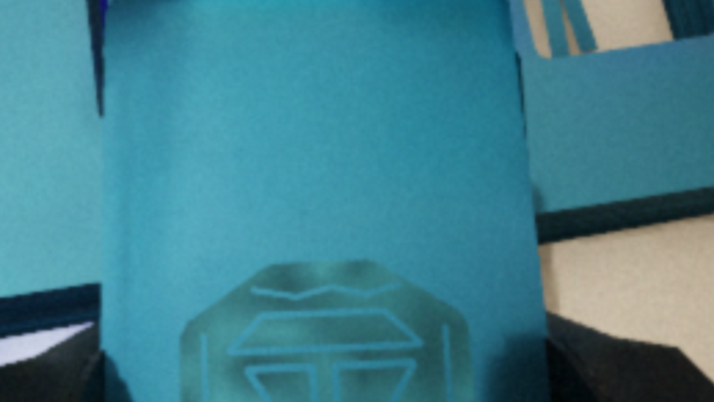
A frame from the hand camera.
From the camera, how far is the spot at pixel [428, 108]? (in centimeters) Around 11.6 centimetres
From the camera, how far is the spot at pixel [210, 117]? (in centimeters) Around 11.4 centimetres
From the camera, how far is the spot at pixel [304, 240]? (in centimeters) Around 11.1 centimetres
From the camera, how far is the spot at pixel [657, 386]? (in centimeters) Around 9.5 centimetres
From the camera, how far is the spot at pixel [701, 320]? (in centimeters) Around 21.5 centimetres
